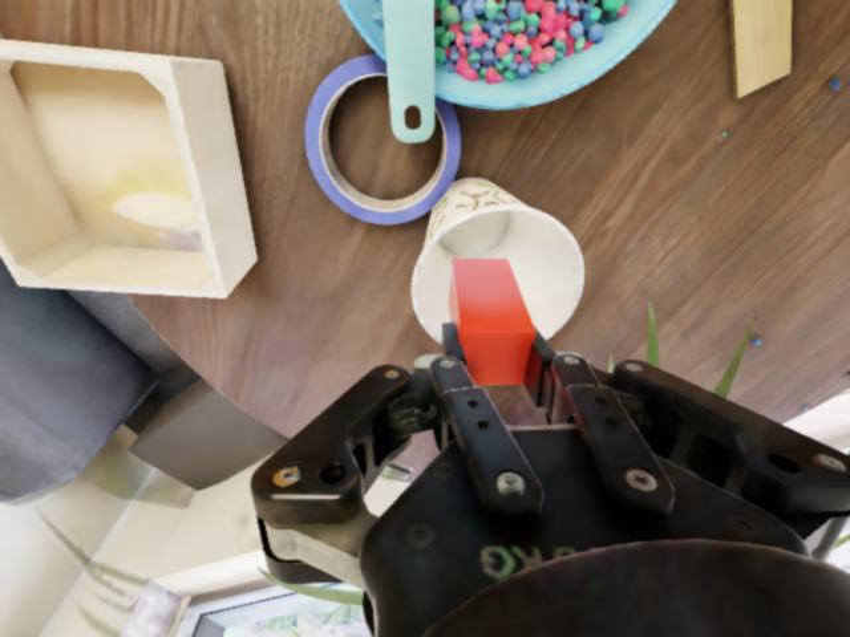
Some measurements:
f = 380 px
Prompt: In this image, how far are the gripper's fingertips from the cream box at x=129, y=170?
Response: 266mm, roughly.

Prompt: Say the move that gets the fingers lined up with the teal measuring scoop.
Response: Correction is 35mm to the left and 111mm up.

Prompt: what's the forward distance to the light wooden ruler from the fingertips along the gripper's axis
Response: I'd say 110mm.

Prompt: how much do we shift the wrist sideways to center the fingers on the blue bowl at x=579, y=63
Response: Best guess: 51mm to the right.

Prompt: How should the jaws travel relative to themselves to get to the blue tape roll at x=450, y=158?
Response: 9mm to the left, 79mm up and 105mm forward to reach the blue tape roll.

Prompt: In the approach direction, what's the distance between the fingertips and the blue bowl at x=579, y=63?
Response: About 64mm, forward only.

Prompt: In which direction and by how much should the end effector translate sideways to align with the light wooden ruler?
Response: Around 167mm to the right.

